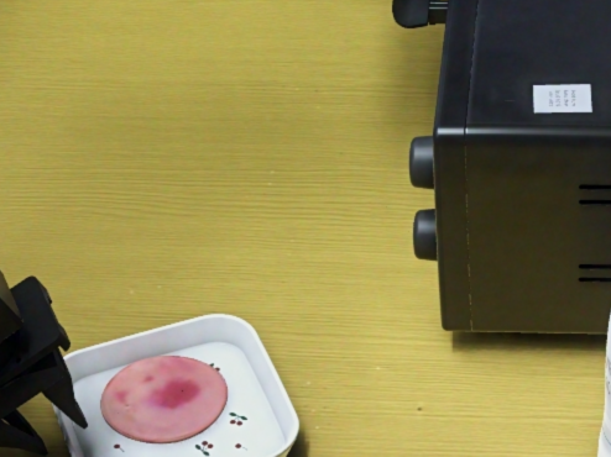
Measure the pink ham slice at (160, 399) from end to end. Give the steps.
Actual size ≈ 8.5 cm
Endpoints: (101, 399), (227, 399)
Apparent size = 227 - 101 = 126 px
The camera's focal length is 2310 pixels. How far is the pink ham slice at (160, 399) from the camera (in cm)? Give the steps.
Depth = focal length × actual size / apparent size = 2310 × 8.5 / 126 = 155.8 cm
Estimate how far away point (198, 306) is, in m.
1.64
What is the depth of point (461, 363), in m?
1.59
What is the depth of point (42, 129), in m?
1.80
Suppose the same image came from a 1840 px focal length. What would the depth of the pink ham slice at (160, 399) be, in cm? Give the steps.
Depth = focal length × actual size / apparent size = 1840 × 8.5 / 126 = 124.1 cm
